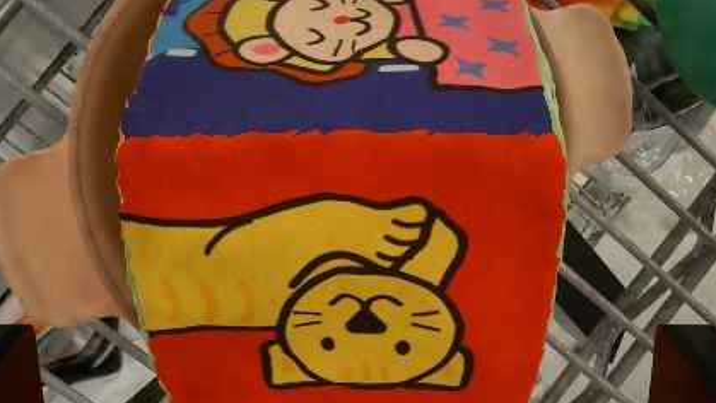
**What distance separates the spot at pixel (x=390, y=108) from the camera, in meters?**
~0.150 meters.

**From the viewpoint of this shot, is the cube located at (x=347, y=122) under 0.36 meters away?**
Yep.

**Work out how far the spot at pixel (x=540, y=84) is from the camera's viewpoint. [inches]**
~6.2 inches.

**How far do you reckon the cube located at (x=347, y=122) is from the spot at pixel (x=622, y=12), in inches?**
~24.1 inches.

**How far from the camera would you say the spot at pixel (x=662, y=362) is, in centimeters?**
~11.8 centimeters.

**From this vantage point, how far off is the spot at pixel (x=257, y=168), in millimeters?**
~150 millimeters.

